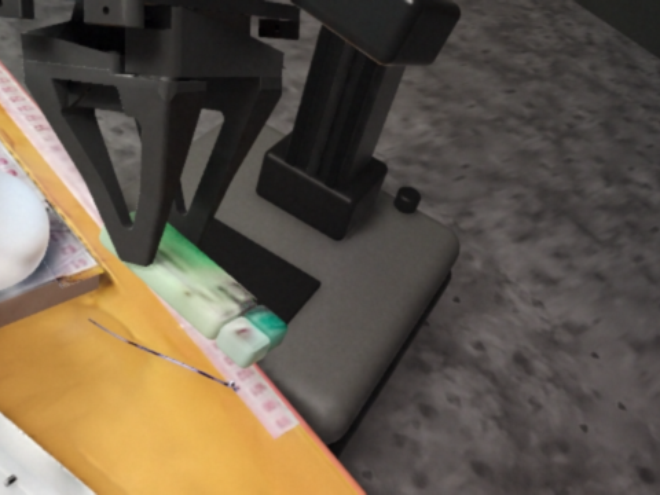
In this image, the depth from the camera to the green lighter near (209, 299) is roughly 274 millimetres.
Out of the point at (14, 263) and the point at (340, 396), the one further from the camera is the point at (340, 396).
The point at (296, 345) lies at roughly 920 millimetres from the camera.
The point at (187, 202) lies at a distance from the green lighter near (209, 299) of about 803 millimetres.
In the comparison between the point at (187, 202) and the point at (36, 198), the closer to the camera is the point at (36, 198).
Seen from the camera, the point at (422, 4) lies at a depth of 202 millimetres.
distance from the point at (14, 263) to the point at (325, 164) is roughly 741 millimetres
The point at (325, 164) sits 1026 millimetres from the camera.
